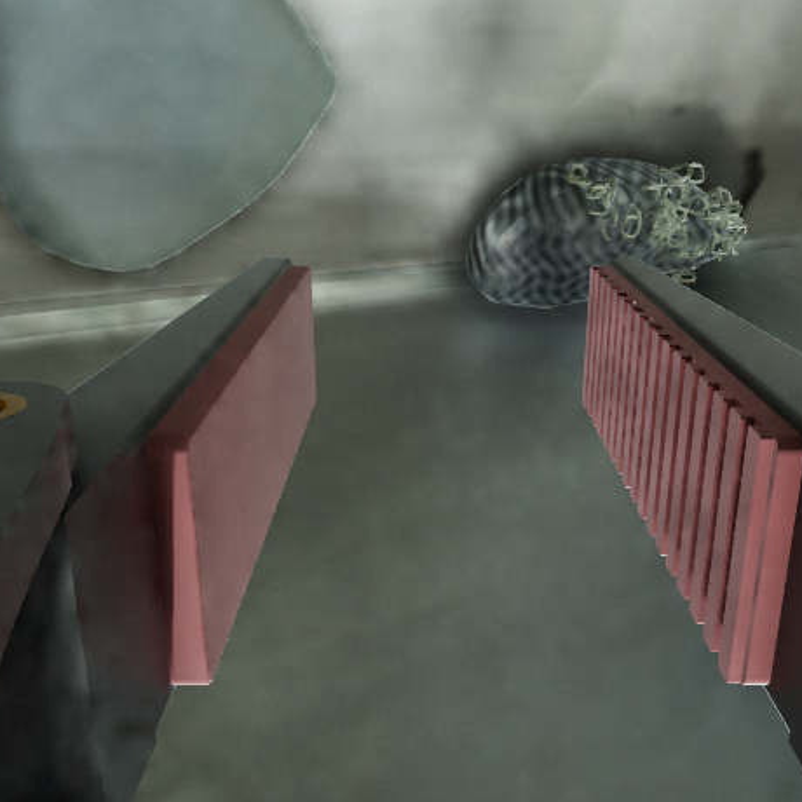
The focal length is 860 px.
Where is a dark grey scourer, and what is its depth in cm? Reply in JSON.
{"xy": [600, 208], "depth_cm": 28.8}
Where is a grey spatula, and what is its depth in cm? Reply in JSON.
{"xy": [117, 108], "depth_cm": 22.1}
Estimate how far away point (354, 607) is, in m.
0.205
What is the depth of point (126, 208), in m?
0.240
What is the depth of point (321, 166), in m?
0.267
